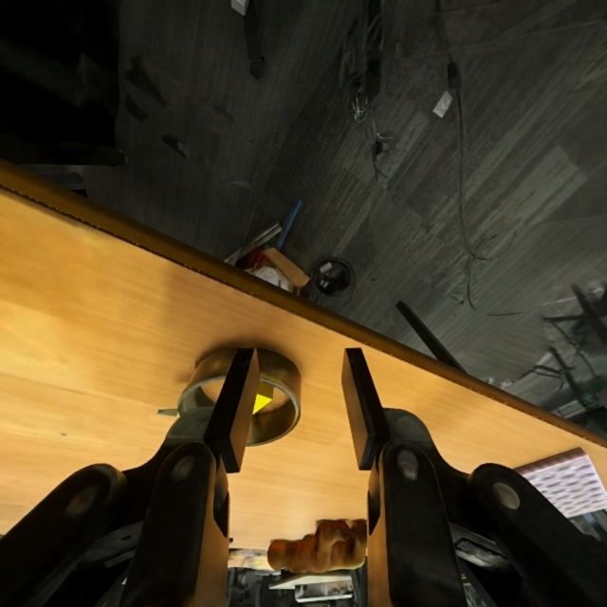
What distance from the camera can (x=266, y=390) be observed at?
0.16 metres

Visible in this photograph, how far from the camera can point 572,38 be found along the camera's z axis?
2.218 feet

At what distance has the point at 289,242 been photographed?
0.99m

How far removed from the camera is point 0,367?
0.15 meters

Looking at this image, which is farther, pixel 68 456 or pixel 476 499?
pixel 68 456

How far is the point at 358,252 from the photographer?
3.378 feet

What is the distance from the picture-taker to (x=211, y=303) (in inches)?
5.11

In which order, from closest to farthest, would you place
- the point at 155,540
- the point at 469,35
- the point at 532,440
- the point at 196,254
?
1. the point at 155,540
2. the point at 196,254
3. the point at 532,440
4. the point at 469,35

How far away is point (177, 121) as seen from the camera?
743 mm

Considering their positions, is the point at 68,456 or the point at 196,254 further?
the point at 68,456

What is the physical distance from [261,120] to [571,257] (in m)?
1.62

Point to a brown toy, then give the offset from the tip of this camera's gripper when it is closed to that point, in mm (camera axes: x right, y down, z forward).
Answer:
(323, 552), offset (36, 396, 264)

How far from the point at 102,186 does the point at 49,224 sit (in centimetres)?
108.0

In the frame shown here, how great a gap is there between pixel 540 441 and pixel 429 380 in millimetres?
209

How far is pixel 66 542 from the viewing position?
3.9 cm

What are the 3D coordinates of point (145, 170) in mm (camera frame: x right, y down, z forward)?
(-606, -512, 815)

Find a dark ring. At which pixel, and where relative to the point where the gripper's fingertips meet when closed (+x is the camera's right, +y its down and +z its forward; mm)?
[271, 362], offset (-20, 15, 48)

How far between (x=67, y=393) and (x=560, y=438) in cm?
49.9

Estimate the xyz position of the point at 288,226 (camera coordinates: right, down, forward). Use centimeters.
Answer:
(-6.6, -34.5, 94.8)
